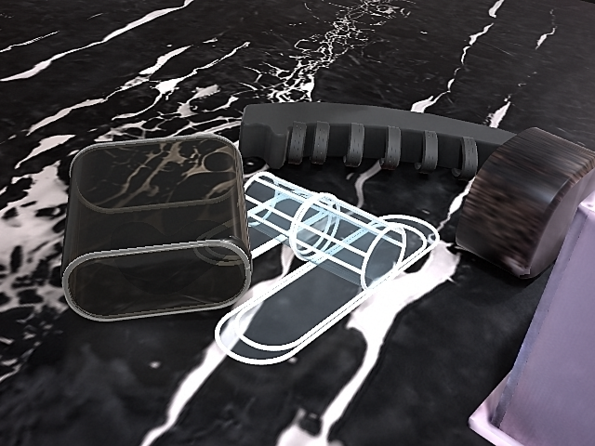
Along the optical axis, what's the offset from the smoky grey plastic holder at (196,241) to the dark grey hair clip at (284,127) in inches?
Answer: 2.9 inches
Please tell me the depth of the clear plastic clip at (351,235) as seen from the camera. Report lengths in inches.
Answer: 6.8 inches
What is the depth value of point (511,182) in inches?
Answer: 7.2 inches
Which is nearer in depth, point (483,150) or the dark brown oval ring at (522,207)?
Answer: the dark brown oval ring at (522,207)
Tell me the distance from the camera to point (572,360). Report lengths in inches.
Answer: 5.2 inches
Is the separation between point (575,174) and the camera under 16 inches?
Answer: yes
Can you see whether point (570,414) or point (527,261) is farther from the camera?
Answer: point (527,261)
